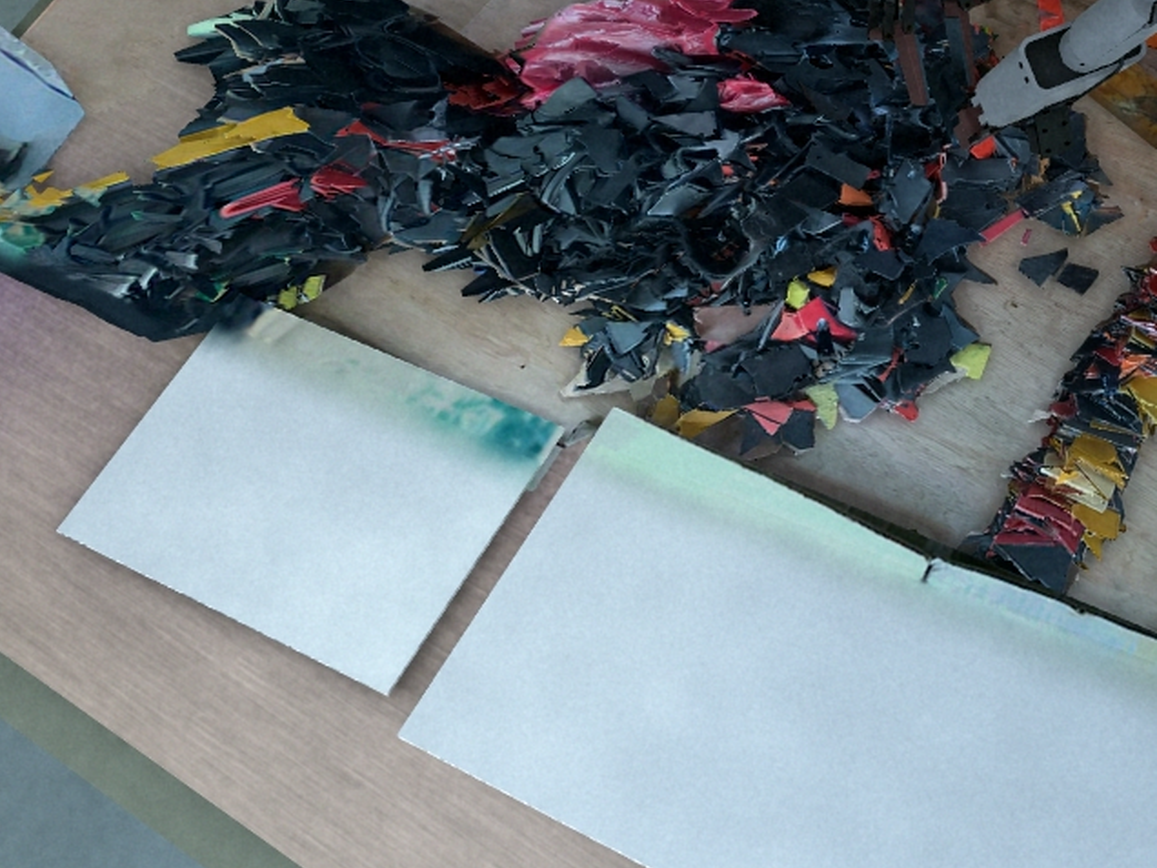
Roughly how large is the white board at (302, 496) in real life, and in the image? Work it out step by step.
Physical span: about 29.7 cm
Edge pixels: (240, 622), (375, 349)
Span in the image = sqrt((375 - 240)^2 + (622 - 349)^2) = 305 px
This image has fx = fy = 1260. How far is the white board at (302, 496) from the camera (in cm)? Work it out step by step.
Depth = focal length * physical span / span in the image = 1260 * 29.7 / 305 = 122.7 cm
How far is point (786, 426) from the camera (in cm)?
117.0
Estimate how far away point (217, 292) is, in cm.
127.9
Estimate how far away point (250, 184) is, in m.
1.273
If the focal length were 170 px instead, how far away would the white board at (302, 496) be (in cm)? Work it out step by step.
Depth = focal length * physical span / span in the image = 170 * 29.7 / 305 = 16.6 cm
